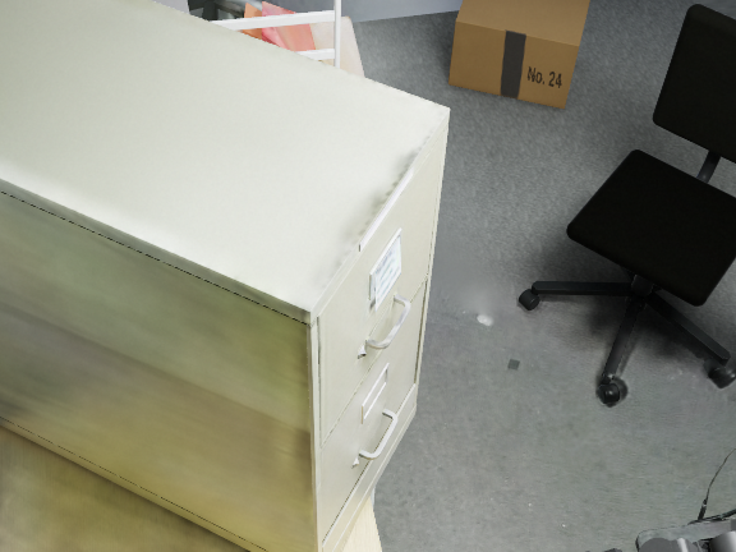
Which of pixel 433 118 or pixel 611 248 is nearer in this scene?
pixel 433 118

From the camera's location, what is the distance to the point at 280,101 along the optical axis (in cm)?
136.5

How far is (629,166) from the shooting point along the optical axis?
3029mm

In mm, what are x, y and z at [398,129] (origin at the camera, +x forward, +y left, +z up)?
(1337, -39, 189)

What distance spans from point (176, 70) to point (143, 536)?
84.2 cm

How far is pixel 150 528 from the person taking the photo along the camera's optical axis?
5.946 feet

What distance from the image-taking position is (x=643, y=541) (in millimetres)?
1944

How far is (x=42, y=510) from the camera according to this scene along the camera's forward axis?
1.83m

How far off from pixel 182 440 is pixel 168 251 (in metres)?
0.47

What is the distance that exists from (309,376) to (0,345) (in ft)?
2.12

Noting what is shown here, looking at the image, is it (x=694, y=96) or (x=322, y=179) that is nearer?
(x=322, y=179)

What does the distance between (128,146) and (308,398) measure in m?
0.39

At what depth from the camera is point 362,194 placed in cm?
126.3

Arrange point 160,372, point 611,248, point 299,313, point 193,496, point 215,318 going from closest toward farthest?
point 299,313
point 215,318
point 160,372
point 193,496
point 611,248

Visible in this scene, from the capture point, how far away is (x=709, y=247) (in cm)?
284.2

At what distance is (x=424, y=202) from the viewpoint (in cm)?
142.8

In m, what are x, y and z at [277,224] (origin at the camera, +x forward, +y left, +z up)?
(1.230, 0.107, 0.061)
